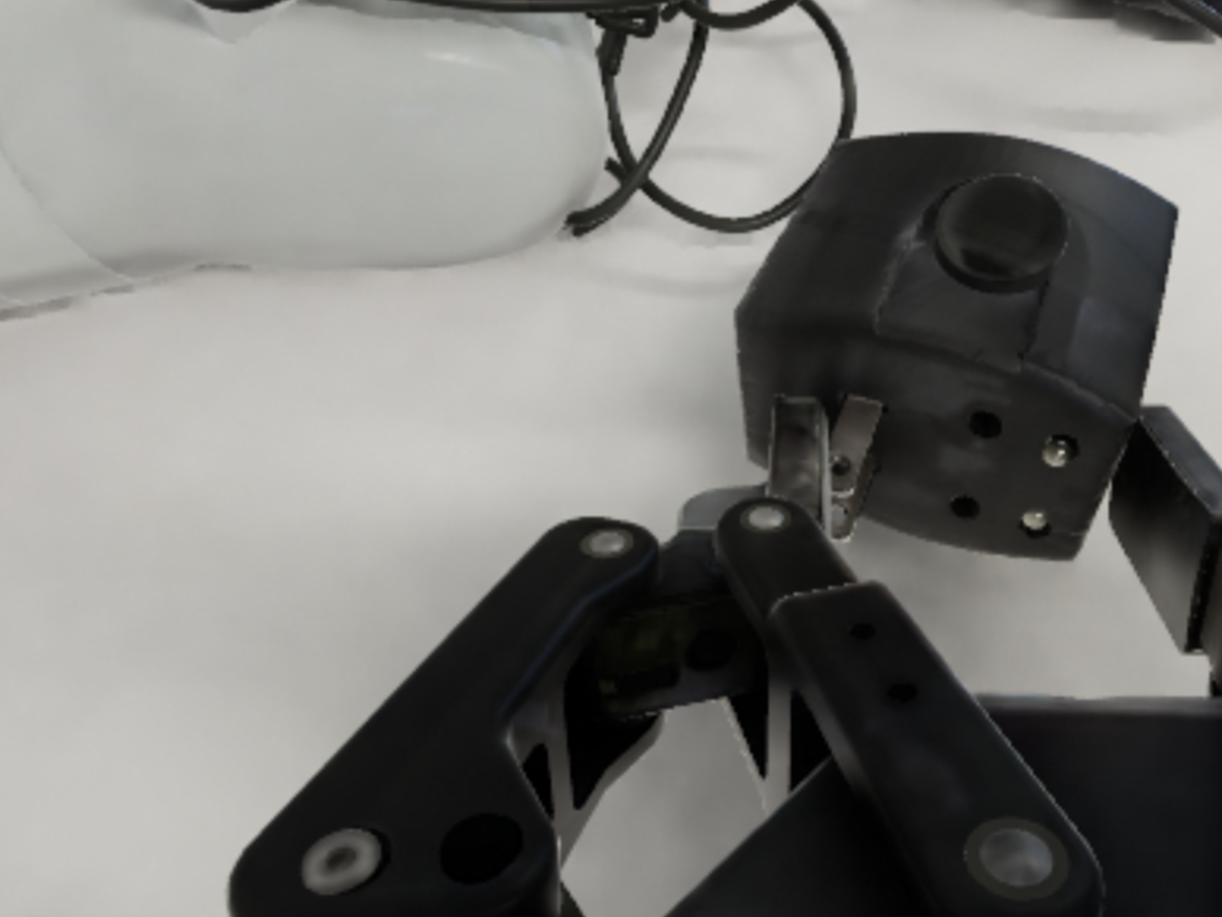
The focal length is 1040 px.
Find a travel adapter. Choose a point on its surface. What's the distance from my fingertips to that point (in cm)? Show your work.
Where the fingertips would meet: pixel (960, 450), depth ≈ 17.1 cm
Travel adapter: pixel (940, 275), depth ≈ 15.4 cm
Ahead = object depth - fingertip depth = 15.4 - 17.1 = -1.7 cm
Right of the fingertips ≈ -0.6 cm
Down from the fingertips ≈ -2.6 cm
Distance = √(ahead² + right² + down²) = √((-1.7)² + (-0.6)² + (-2.6)²) = 3.2 cm
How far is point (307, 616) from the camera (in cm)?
21.2
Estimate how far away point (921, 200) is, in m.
0.16
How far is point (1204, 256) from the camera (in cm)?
24.7
